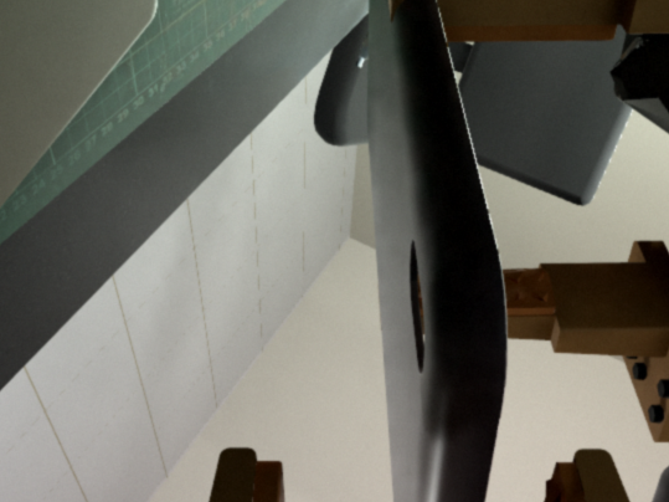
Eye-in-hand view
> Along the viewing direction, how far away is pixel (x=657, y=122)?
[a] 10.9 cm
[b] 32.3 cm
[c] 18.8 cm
c
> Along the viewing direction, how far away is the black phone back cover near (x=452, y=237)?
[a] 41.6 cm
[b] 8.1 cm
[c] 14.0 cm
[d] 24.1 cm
b
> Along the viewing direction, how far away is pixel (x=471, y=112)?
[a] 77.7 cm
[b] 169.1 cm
b
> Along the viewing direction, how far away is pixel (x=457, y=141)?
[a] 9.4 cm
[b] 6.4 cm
a
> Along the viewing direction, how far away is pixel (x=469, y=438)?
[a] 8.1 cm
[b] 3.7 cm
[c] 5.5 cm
a
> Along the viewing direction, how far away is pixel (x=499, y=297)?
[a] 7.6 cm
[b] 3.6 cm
a
